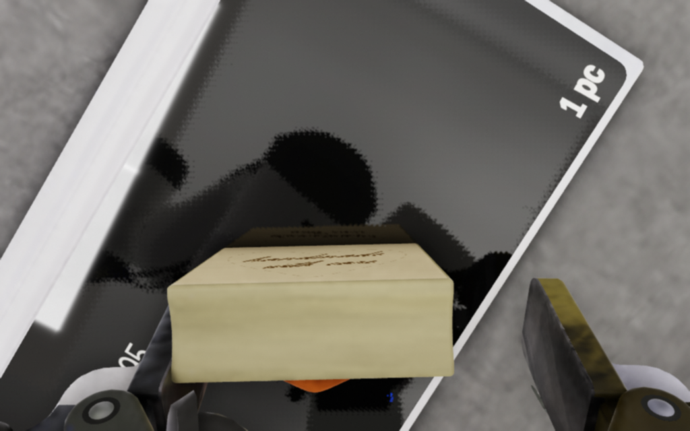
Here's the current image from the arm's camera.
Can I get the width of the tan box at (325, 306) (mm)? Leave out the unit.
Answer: 52
